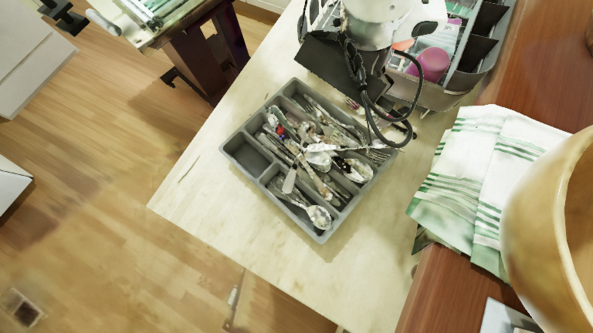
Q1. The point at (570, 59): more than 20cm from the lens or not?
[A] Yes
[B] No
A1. [A]

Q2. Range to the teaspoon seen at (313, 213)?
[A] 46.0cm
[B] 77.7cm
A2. [A]

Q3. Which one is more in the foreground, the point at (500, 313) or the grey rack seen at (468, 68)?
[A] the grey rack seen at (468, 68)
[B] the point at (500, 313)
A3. [B]

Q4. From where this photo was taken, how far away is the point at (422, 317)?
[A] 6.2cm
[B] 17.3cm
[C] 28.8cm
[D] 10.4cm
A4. [C]

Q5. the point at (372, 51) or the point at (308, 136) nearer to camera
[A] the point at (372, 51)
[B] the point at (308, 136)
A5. [A]

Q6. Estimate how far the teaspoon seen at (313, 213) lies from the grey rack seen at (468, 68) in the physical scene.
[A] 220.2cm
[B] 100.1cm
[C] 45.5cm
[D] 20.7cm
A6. [C]

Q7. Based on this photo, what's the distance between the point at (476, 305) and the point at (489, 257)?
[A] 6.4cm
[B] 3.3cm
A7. [A]

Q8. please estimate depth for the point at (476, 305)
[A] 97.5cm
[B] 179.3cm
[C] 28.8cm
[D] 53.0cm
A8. [C]

